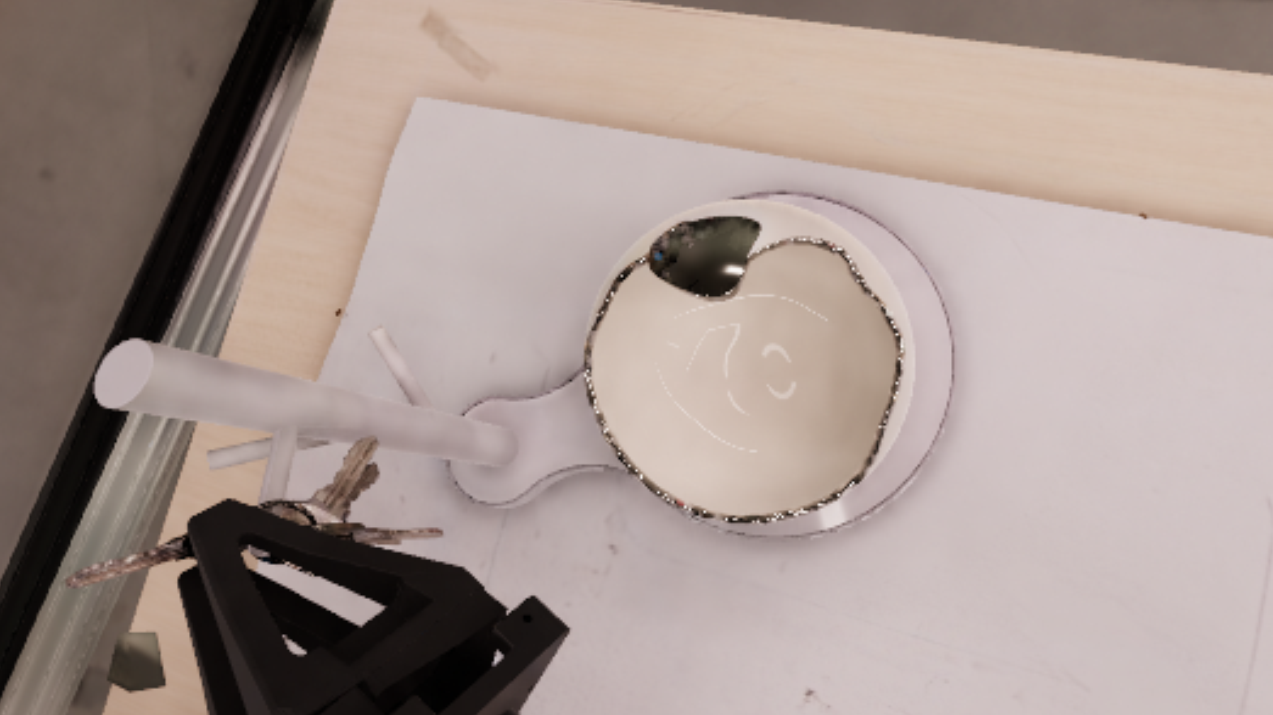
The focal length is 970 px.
Give your best guess for how wide the white bowl is. Spell it out.
=> One hundred thirty-eight millimetres.
Is the white peg stand at pixel (139, 378) nearer the camera than the white bowl, or is it the reverse?
=> The white peg stand.
